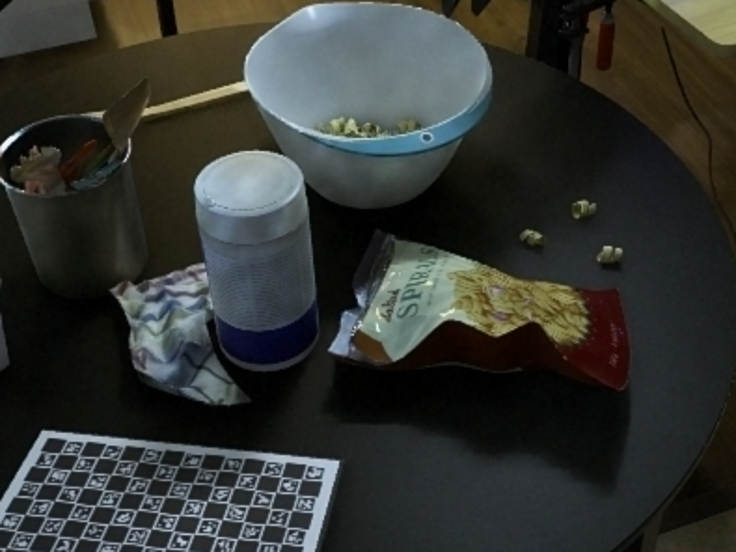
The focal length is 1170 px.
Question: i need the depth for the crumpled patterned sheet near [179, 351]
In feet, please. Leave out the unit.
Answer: 4.0

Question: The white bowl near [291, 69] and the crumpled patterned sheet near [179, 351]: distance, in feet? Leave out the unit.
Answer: 1.4

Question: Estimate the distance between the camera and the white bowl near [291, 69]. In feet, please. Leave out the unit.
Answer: 4.8

